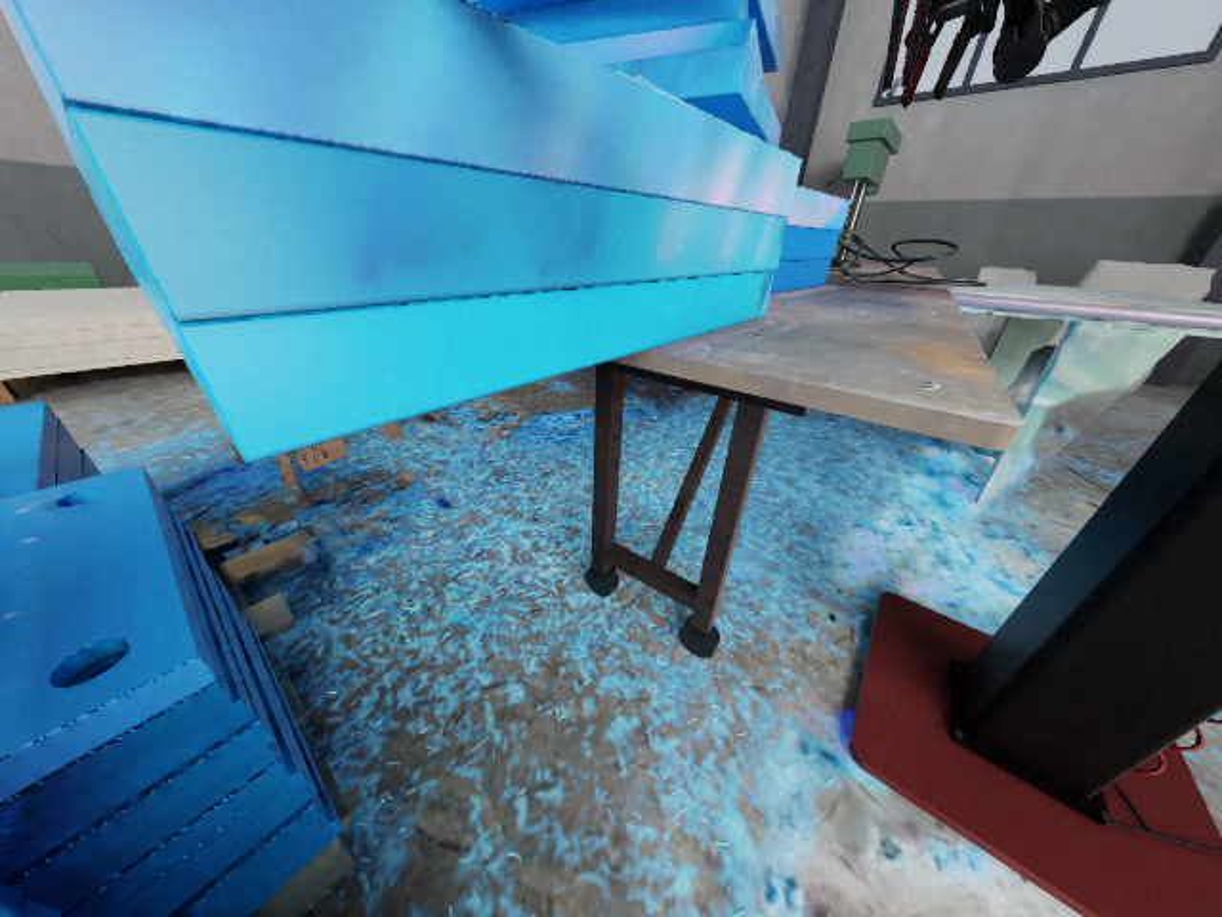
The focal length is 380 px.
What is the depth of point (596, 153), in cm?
12.9
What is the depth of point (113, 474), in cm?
48.6
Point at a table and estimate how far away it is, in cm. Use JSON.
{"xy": [902, 379], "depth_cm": 16.6}
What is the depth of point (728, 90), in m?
0.338
